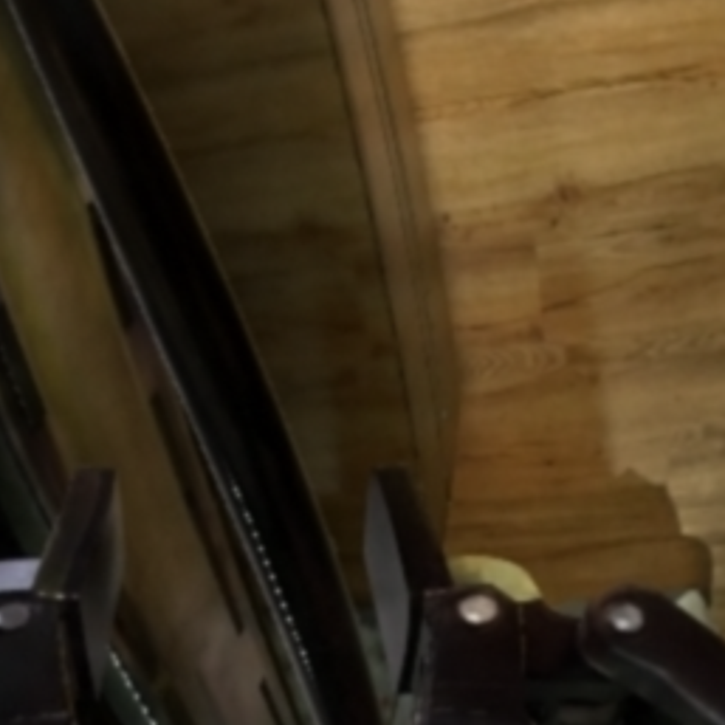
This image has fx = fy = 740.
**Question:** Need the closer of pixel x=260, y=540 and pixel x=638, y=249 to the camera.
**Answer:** pixel x=260, y=540

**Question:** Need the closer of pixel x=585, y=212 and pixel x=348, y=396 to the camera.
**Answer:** pixel x=348, y=396

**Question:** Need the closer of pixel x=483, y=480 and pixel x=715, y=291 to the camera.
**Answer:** pixel x=715, y=291

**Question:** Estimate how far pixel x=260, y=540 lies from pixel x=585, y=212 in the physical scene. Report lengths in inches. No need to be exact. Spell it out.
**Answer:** thirty-five inches

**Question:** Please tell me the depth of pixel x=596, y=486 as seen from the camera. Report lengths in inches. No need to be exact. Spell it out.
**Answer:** forty-eight inches

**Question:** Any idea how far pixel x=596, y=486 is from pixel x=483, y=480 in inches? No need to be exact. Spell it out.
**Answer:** eight inches

